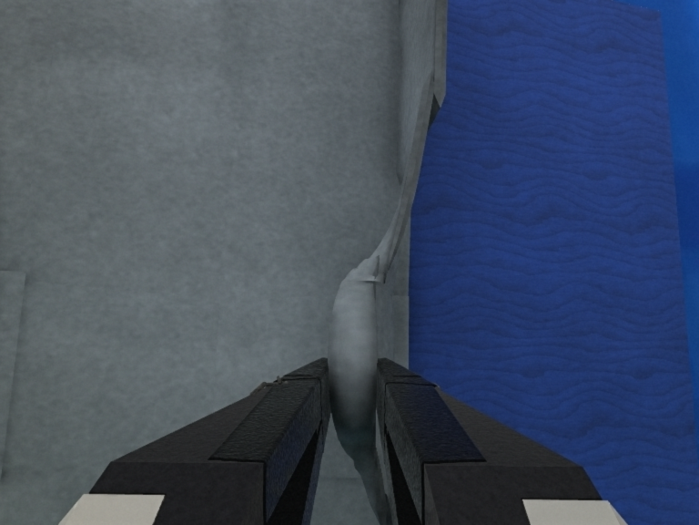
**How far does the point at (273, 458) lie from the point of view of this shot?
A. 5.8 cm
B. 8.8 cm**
B

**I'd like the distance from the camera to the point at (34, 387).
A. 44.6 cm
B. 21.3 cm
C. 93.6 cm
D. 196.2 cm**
B

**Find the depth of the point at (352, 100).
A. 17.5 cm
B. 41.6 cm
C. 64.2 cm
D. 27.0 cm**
D

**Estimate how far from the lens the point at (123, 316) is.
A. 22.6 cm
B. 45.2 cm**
A

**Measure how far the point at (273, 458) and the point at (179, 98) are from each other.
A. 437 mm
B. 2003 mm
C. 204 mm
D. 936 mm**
C

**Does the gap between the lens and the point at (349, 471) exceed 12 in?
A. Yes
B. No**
B

